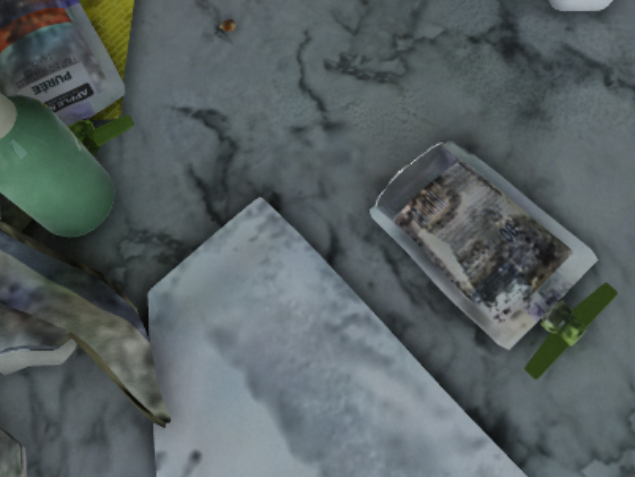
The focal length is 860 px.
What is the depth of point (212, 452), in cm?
44.9
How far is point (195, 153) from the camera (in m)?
0.541
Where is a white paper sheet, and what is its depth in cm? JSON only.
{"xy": [263, 375], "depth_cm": 46.2}
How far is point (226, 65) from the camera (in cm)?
56.7
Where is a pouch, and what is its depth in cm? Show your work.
Location: (444, 220)
Endpoints: (407, 165), (552, 304)
Size in pixels = sqrt((552 - 407)^2 + (304 - 165)^2) = 201 px
Physical size ≈ 10.8 cm
Depth = focal length * physical size / size in pixels = 860 * 10.8 / 201 = 46.2 cm
